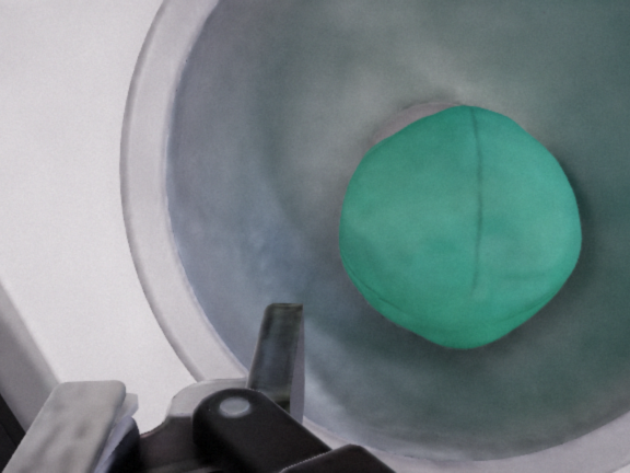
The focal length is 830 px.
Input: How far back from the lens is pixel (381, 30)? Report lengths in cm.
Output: It's 24.7 cm away.
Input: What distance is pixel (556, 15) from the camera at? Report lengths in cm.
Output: It's roughly 23.7 cm from the lens.
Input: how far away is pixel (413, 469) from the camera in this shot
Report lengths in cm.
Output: That's 19.9 cm.
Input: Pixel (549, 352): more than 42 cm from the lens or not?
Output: No.
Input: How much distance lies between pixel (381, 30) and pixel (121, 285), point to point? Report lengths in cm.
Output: Looks like 10.9 cm.
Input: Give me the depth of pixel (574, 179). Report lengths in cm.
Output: That's 25.1 cm.
